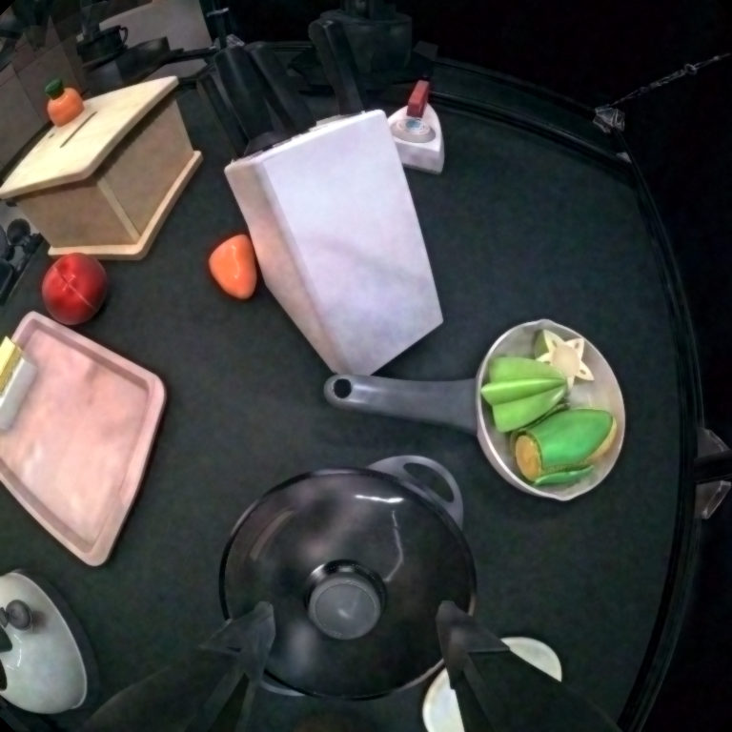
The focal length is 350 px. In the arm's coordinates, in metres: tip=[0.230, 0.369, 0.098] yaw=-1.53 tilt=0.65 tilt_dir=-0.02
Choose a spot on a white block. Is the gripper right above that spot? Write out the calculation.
White block: at (324, 192)
Spot straight below the gripper: (353, 599)
Offset right in the picture ≈ -0.014 m
Offset up in the picture ≈ 0.164 m
Picture right, in the arm's axes = (cos(yaw), sin(yaw)) = (cos(-1.53), sin(-1.53)) = (0.041, -0.999)
Picture up, in the arm's axes = (-sin(yaw), cos(yaw)) = (0.999, 0.041)
Move = offset right * picture right + offset up * picture up = -0.014 * (0.041, -0.999) + 0.164 * (0.999, 0.041) = (0.163, 0.021) m
Target = tip + move = (0.230, 0.369) + (0.163, 0.021) = (0.393, 0.390) m
Distance to move = sqrt(0.163^2 + 0.021^2) = 0.164 m
Lined up (within 0.02 m)? 0.164 >= 0.02, so no
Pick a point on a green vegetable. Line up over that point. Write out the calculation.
Green vegetable: at (568, 440)
Spot straight below the gripper: (353, 599)
Offset right in the picture ≈ 0.122 m
Offset up in the picture ≈ 0.062 m
Picture right, in the arm's axes = (cos(yaw), sin(yaw)) = (cos(-1.53), sin(-1.53)) = (0.041, -0.999)
Picture up, in the arm's axes = (-sin(yaw), cos(yaw)) = (0.999, 0.041)
Move = offset right * picture right + offset up * picture up = 0.122 * (0.041, -0.999) + 0.062 * (0.999, 0.041) = (0.067, -0.119) m
Target = tip + move = (0.230, 0.369) + (0.067, -0.119) = (0.297, 0.250) m
Distance to move = sqrt(0.067^2 + (-0.119)^2) = 0.137 m
Lined up before the move (within 0.02 m)? 0.137 >= 0.02, so no
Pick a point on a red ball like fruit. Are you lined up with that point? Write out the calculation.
Red ball like fruit: at (71, 273)
Spot straight below the gripper: (353, 599)
Offset right in the picture ≈ -0.218 m
Offset up in the picture ≈ 0.177 m
Picture right, in the arm's axes = (cos(yaw), sin(yaw)) = (cos(-1.53), sin(-1.53)) = (0.041, -0.999)
Picture up, in the arm's axes = (-sin(yaw), cos(yaw)) = (0.999, 0.041)
Move = offset right * picture right + offset up * picture up = -0.218 * (0.041, -0.999) + 0.177 * (0.999, 0.041) = (0.168, 0.225) m
Target = tip + move = (0.230, 0.369) + (0.168, 0.225) = (0.398, 0.594) m
Distance to move = sqrt(0.168^2 + 0.225^2) = 0.281 m
Lined up (within 0.02 m)? 0.281 >= 0.02, so no
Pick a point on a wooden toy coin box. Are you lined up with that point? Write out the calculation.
Wooden toy coin box: at (102, 187)
Spot straight below the gripper: (353, 599)
Offset right in the picture ≈ -0.197 m
Offset up in the picture ≈ 0.237 m
Picture right, in the arm's axes = (cos(yaw), sin(yaw)) = (cos(-1.53), sin(-1.53)) = (0.041, -0.999)
Picture up, in the arm's axes = (-sin(yaw), cos(yaw)) = (0.999, 0.041)
Move = offset right * picture right + offset up * picture up = -0.197 * (0.041, -0.999) + 0.237 * (0.999, 0.041) = (0.229, 0.207) m
Target = tip + move = (0.230, 0.369) + (0.229, 0.207) = (0.459, 0.576) m
Distance to move = sqrt(0.229^2 + 0.207^2) = 0.309 m
Lined up (within 0.02 m)? 0.309 >= 0.02, so no
